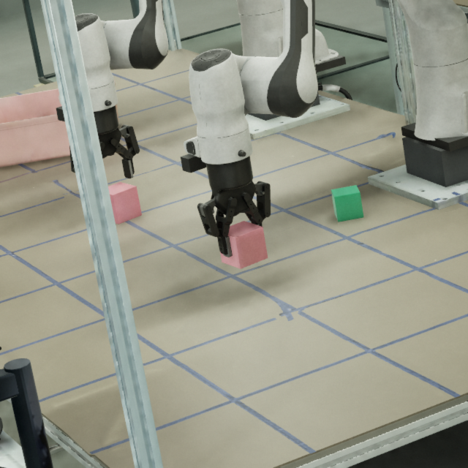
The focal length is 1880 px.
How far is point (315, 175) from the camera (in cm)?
380.3
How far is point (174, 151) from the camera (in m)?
4.141
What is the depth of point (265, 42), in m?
4.167
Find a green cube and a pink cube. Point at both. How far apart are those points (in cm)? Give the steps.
Green cube: pixel (353, 209), depth ≈ 350.4 cm
Pink cube: pixel (247, 240), depth ≈ 319.6 cm
Difference in the image plane ≈ 20.8 cm
Depth difference = 350.4 - 319.6 = 30.8 cm
Distance = √(difference in the image plane² + depth difference²) = √(20.8² + 30.8²) = 37.2 cm
